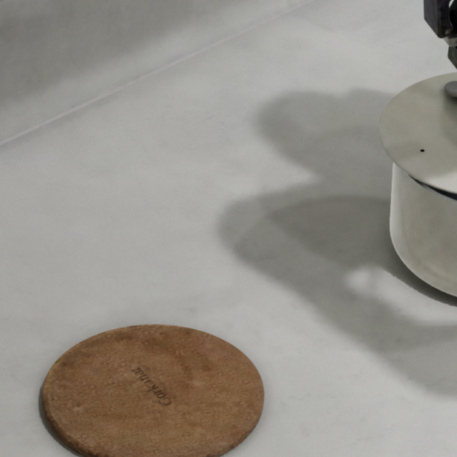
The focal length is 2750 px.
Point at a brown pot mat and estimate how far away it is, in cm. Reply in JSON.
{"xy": [183, 380], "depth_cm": 229.4}
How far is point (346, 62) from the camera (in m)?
2.728
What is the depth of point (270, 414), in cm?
227.8
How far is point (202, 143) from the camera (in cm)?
260.1
